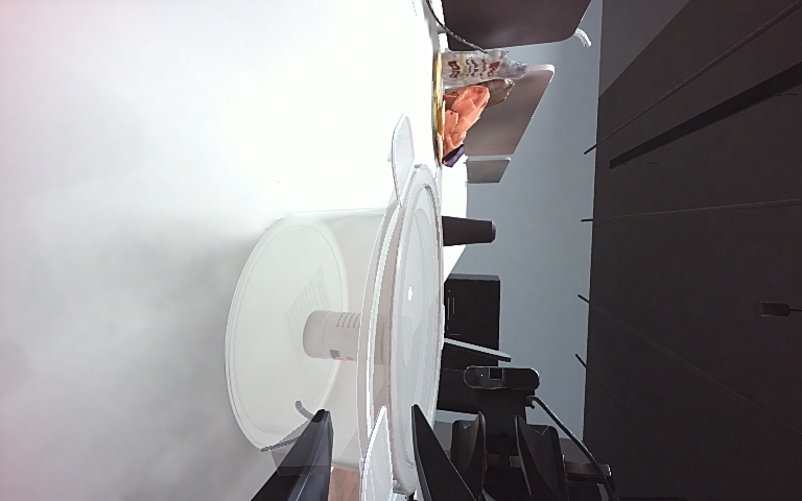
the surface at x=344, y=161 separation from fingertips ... 22.3 centimetres.
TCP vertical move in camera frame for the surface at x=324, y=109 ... Up.
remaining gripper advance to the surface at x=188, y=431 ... 2.6 centimetres.
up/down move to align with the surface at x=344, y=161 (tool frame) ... Up by 6.2 centimetres.
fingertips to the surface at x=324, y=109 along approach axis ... 18.5 centimetres.
